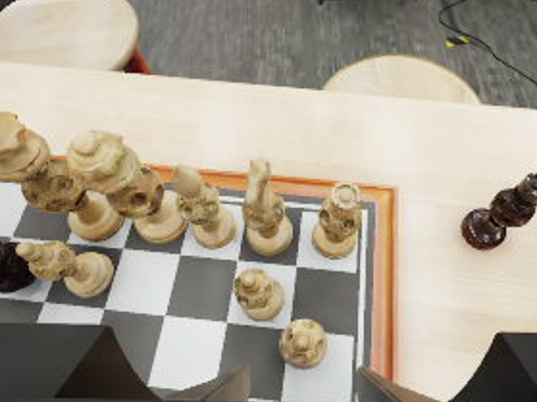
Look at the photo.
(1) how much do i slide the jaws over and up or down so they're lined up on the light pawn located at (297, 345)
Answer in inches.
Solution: 0.1 left, 0.1 up
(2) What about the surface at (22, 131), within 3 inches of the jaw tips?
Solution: No.
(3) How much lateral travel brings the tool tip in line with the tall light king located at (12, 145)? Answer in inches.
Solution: 5.1 left
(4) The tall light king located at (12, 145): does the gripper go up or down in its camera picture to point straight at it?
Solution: up
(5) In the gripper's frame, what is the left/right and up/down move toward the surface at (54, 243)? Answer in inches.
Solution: 5.5 left, 0.7 up
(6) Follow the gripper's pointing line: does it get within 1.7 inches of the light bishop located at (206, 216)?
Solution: No.
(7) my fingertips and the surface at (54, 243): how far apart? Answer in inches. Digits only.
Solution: 6.1
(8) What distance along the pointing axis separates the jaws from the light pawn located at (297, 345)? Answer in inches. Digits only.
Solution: 0.5
